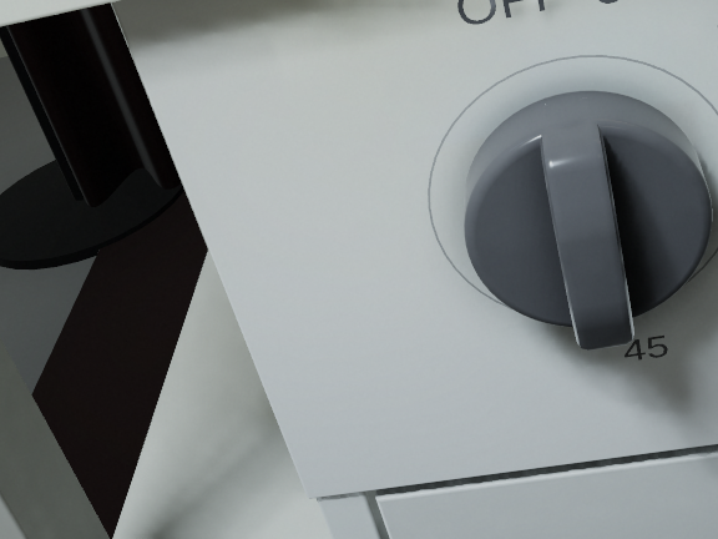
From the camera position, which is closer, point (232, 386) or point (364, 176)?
point (364, 176)

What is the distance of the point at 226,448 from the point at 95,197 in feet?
3.301

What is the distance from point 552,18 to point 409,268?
0.052m

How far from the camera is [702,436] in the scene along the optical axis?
0.223m

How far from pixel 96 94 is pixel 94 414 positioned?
449 millimetres

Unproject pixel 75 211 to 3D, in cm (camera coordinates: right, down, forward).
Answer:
(-32.3, -6.6, 132.9)

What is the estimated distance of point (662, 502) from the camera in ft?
0.771

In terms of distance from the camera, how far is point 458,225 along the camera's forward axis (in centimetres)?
20.0

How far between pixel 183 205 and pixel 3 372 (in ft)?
3.360

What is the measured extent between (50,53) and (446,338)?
1.115 meters

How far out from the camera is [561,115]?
177mm

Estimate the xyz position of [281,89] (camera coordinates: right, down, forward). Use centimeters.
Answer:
(-1.3, -2.9, 18.8)

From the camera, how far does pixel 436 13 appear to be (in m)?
0.178

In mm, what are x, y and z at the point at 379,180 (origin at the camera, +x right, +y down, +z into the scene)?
(3, -15, 196)

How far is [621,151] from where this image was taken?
175mm

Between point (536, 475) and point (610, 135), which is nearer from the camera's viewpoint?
point (610, 135)

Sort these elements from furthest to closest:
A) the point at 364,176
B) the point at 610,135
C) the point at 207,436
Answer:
the point at 207,436, the point at 364,176, the point at 610,135

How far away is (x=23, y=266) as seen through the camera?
1269mm

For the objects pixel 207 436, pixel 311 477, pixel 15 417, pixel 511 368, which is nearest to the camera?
pixel 511 368

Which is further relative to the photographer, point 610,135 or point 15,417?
point 15,417

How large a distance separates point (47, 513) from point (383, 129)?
146mm

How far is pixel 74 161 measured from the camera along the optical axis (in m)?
1.294

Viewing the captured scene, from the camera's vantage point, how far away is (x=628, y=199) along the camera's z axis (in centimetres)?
17.9
